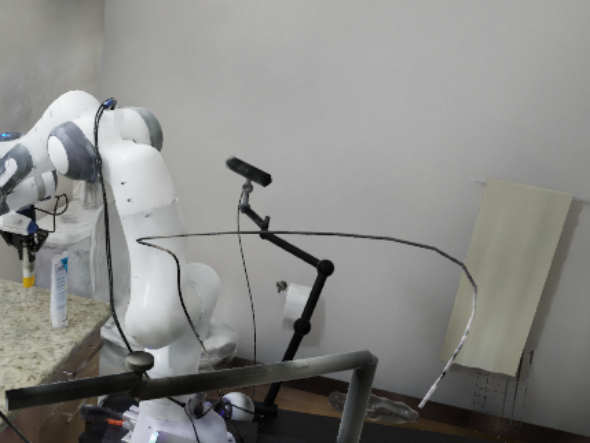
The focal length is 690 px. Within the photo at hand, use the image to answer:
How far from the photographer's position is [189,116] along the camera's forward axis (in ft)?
9.405

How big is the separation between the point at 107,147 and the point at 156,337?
347 mm

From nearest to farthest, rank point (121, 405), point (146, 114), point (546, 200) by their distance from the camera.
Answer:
point (146, 114), point (121, 405), point (546, 200)

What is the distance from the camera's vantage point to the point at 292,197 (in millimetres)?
2893

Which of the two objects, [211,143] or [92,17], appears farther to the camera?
[211,143]

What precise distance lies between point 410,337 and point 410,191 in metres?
0.646

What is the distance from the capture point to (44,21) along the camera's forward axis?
92.71 inches

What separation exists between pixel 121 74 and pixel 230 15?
51.4 cm

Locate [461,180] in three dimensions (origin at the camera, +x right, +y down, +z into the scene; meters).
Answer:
(0.649, -0.155, 2.759)

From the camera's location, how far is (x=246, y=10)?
2.710 m

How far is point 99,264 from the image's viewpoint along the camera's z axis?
2464 millimetres

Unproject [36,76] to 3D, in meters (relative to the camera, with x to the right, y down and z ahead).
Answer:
(-0.872, -0.486, 2.359)

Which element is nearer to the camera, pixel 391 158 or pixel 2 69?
pixel 2 69

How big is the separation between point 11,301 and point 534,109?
193.9 cm

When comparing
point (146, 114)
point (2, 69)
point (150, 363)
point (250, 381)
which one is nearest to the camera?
point (150, 363)

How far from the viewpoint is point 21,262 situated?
96.92 inches

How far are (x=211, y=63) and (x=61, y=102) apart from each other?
1.538 m

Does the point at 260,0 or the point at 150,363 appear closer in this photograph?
the point at 150,363

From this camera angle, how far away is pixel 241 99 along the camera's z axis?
2811 millimetres

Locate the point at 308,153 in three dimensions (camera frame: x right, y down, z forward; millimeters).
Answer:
(54, -270, 2828)

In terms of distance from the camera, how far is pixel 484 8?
2572 millimetres

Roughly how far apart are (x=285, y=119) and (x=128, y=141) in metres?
1.584

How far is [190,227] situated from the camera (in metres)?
3.009
